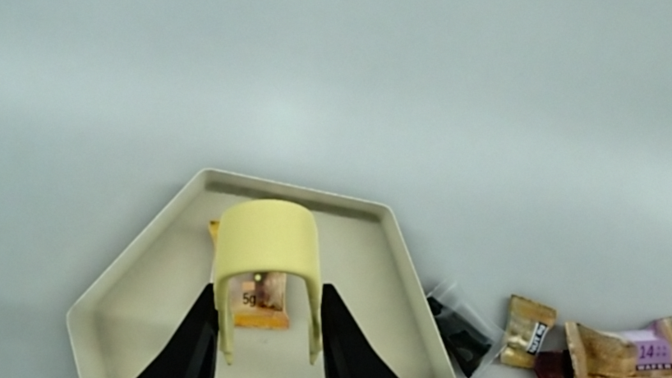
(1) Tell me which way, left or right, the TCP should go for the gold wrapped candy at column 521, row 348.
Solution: right
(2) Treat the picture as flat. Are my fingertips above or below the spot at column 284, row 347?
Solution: above
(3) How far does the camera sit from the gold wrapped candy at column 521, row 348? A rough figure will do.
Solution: around 26 centimetres
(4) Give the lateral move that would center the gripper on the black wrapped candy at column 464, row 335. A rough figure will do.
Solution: 12 centimetres right
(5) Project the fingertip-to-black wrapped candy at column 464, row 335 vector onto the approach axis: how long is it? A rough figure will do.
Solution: around 7 centimetres
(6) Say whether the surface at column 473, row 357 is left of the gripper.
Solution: no
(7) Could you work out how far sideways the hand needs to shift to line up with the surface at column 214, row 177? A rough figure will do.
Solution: 4 centimetres left
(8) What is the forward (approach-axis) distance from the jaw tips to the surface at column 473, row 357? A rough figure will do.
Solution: around 6 centimetres
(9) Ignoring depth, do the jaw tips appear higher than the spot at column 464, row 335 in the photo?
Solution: yes
